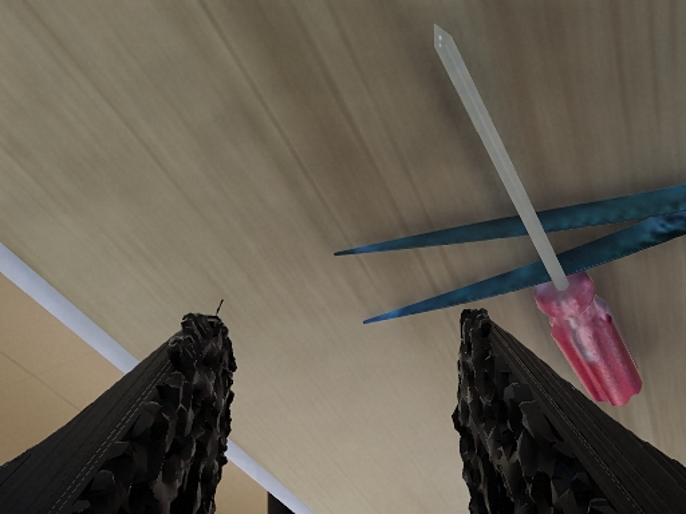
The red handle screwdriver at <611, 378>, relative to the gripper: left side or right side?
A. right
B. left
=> A. right
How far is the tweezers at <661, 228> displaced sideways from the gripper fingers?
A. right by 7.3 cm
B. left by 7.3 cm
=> A. right by 7.3 cm
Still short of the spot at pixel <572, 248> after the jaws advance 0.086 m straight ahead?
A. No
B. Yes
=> A. No
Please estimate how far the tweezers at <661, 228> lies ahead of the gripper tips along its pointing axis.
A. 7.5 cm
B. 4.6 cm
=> B. 4.6 cm
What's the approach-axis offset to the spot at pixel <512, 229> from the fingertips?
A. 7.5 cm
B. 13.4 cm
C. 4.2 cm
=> C. 4.2 cm
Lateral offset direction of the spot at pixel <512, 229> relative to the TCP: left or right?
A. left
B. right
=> B. right
